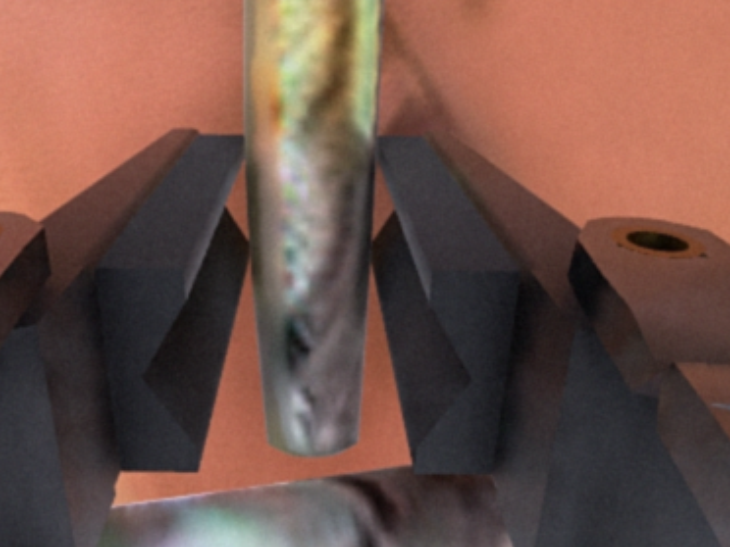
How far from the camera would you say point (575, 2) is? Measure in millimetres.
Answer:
150 mm.
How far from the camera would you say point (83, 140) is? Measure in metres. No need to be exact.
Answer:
0.14 m.
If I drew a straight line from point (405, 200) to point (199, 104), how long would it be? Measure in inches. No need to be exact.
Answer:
3 in.
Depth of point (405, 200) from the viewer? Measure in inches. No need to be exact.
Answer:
3 in.
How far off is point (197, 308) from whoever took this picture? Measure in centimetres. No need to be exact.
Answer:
8 cm.
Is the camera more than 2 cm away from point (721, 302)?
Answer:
Yes.
